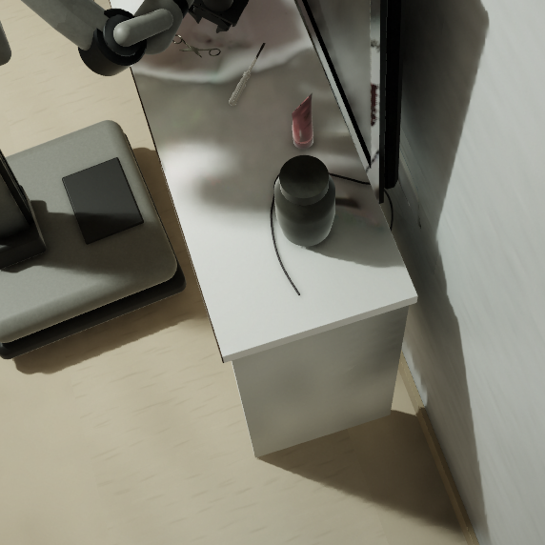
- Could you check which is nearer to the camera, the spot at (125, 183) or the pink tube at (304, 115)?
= pink tube at (304, 115)
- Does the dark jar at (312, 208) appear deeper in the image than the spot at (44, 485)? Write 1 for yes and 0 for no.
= 0
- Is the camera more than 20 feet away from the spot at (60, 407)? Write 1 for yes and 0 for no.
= 0
